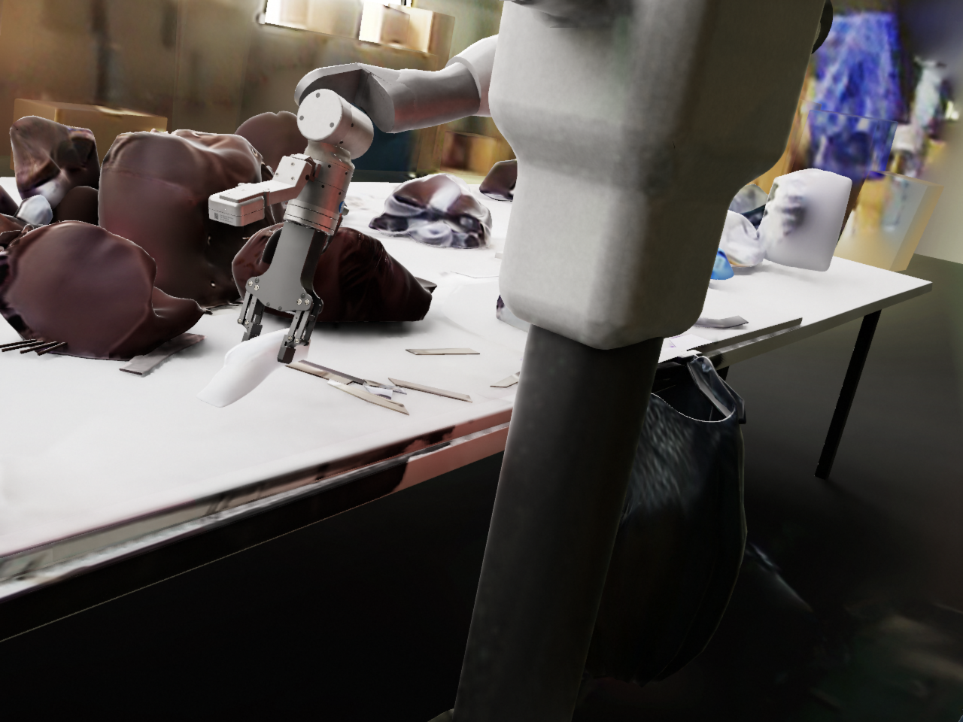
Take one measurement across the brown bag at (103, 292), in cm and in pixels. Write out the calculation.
Real size ≈ 15.7 cm
Edge pixels: (92, 359), (113, 233)
Size in pixels = sqrt((113 - 92)^2 + (359 - 233)^2) = 128 px
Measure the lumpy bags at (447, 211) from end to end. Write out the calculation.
Real size ≈ 27.0 cm
Edge pixels: (389, 195), (491, 224)
Size in pixels = sqrt((491 - 389)^2 + (224 - 195)^2) = 106 px
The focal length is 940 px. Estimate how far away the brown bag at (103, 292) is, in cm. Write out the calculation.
Depth = focal length * real size / size in pixels = 940 * 15.7 / 128 = 115.3 cm
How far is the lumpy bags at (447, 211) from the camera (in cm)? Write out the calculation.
Depth = focal length * real size / size in pixels = 940 * 27.0 / 106 = 239.4 cm
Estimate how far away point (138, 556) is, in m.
0.75
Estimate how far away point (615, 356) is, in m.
0.85
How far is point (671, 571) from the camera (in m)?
1.41
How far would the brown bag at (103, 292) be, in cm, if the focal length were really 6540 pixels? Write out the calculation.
Depth = focal length * real size / size in pixels = 6540 * 15.7 / 128 = 802.2 cm
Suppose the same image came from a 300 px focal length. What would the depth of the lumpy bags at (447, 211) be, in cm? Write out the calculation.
Depth = focal length * real size / size in pixels = 300 * 27.0 / 106 = 76.4 cm
